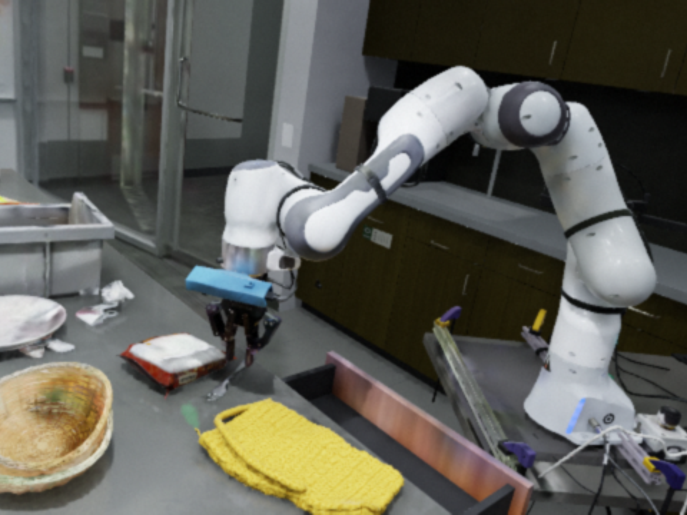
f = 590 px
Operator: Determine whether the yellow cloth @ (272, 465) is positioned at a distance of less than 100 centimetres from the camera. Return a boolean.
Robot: True
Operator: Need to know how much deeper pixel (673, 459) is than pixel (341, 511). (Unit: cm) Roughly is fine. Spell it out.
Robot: Forty-one centimetres
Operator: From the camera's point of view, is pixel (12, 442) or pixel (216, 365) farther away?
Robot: Pixel (216, 365)
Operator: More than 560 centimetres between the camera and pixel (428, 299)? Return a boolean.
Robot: False
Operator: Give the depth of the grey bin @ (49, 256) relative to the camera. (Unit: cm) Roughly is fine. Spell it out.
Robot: One hundred twenty-one centimetres
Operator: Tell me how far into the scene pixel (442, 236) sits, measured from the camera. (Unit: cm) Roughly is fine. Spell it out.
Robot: Two hundred seventy-four centimetres
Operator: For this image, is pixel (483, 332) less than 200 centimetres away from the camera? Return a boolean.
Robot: False
